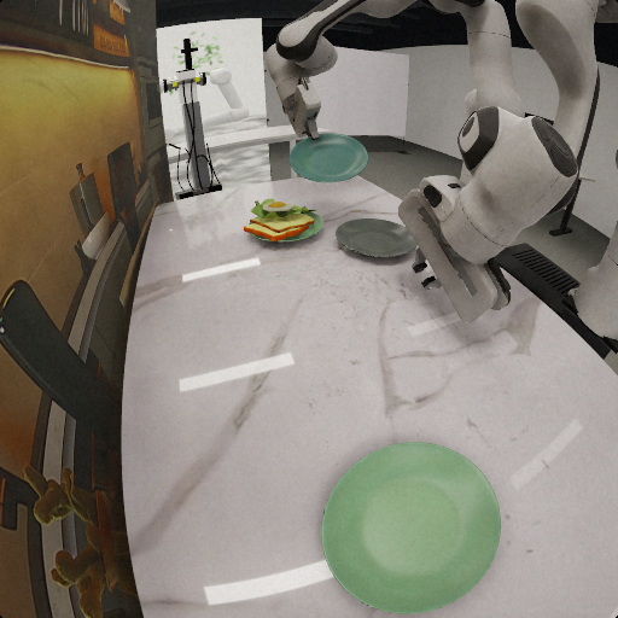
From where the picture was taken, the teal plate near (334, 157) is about 633 mm away.
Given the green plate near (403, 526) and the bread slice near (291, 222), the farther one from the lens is the bread slice.
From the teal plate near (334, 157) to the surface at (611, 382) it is 734 mm.
